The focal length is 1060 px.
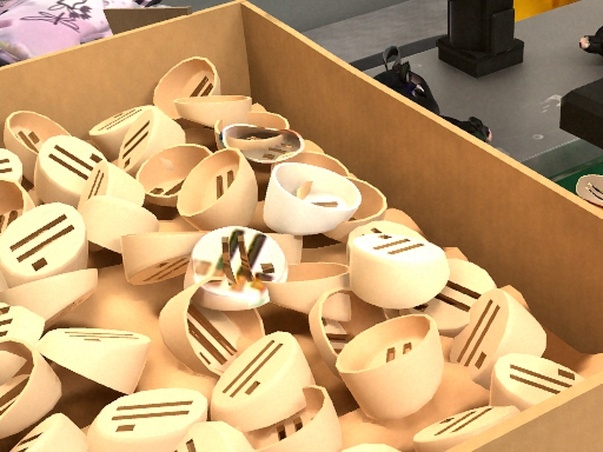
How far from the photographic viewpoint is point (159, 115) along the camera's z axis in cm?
76.0

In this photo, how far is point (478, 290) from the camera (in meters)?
0.60

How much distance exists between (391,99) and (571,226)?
0.17 metres

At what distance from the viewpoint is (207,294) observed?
0.59 metres

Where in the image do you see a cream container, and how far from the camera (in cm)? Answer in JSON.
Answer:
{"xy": [211, 256], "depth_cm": 60.7}

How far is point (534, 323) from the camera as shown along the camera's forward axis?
1.849 feet

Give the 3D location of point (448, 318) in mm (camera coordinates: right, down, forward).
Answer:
(82, 52, 592)

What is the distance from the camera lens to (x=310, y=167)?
2.230 feet

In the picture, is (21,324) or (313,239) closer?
(21,324)

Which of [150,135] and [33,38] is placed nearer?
[150,135]

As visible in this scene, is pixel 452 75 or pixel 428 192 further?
pixel 452 75

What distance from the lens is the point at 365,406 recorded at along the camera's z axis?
0.53m

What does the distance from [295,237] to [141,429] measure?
0.614 ft

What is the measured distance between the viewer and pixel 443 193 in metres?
0.69

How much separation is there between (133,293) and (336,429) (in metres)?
0.19

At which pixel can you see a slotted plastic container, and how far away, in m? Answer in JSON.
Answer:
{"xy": [331, 188], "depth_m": 0.684}

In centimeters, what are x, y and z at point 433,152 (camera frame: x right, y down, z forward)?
(8.5, -4.7, 68.4)

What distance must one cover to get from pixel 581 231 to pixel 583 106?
0.437ft

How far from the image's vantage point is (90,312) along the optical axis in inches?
25.22
